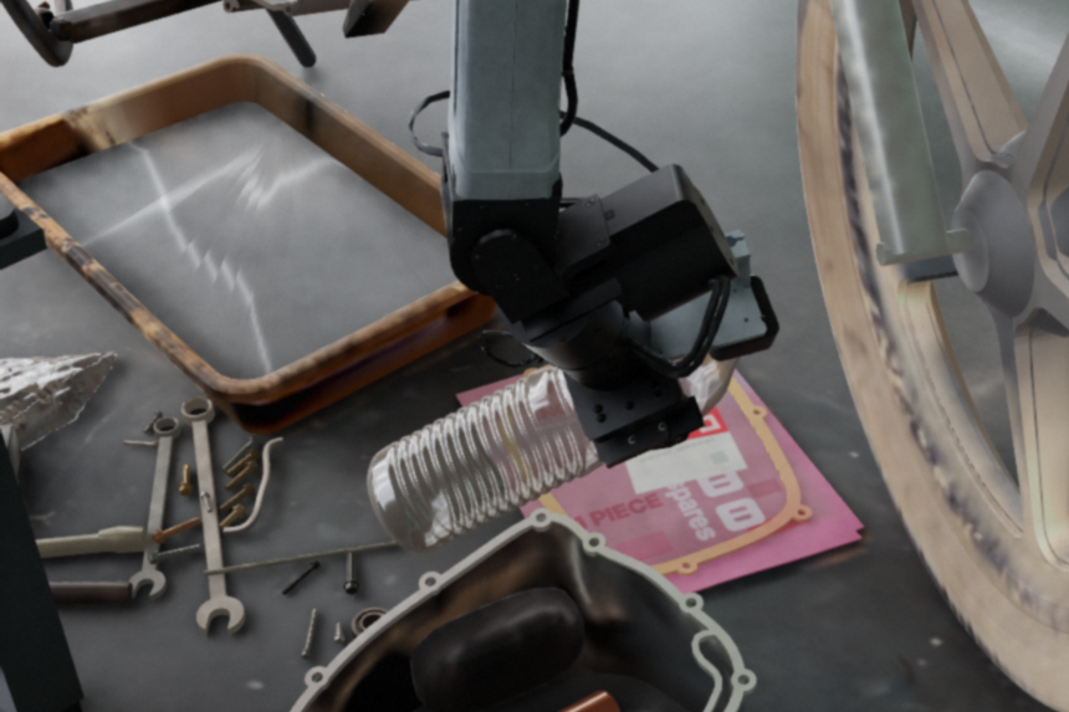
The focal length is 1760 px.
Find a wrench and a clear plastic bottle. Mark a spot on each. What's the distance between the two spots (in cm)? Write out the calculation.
Wrench: pixel (154, 578), depth ~ 121.6 cm
Clear plastic bottle: pixel (467, 451), depth ~ 113.8 cm
Gap across the image ~ 24.3 cm
Depth gap = 121.6 - 113.8 = 7.8 cm
Straight-line distance = sqrt(gap across the image**2 + depth gap**2) = sqrt(24.3**2 + 7.8**2) = 25.5 cm
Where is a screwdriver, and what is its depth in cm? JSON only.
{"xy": [81, 590], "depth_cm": 119.5}
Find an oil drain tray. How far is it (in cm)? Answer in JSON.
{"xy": [316, 261], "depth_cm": 145.0}
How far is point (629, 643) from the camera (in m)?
1.13
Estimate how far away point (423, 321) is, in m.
1.37
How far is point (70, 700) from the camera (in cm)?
111.1
